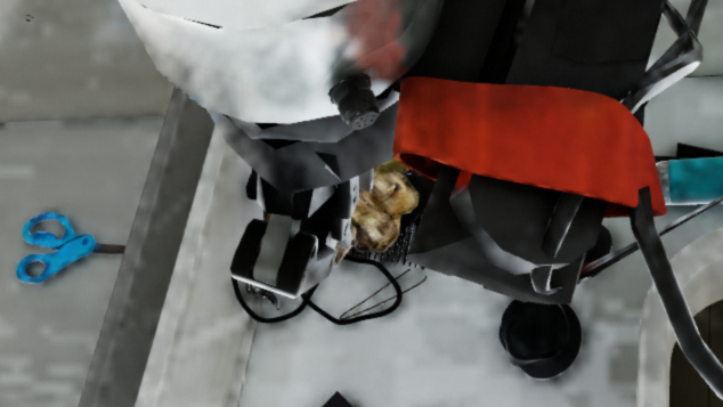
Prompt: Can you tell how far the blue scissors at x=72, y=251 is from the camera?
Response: The camera is 60.8 cm from the blue scissors at x=72, y=251.

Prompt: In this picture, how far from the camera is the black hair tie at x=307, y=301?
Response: The camera is 49.6 cm from the black hair tie at x=307, y=301.

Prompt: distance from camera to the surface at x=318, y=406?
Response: It's roughly 46.6 cm from the lens.

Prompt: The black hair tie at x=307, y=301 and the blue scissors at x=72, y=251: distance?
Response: Around 24.3 cm.

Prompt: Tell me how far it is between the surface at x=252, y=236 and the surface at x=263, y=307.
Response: Around 26.1 cm.

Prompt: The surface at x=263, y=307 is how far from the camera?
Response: Maybe 51.2 cm.

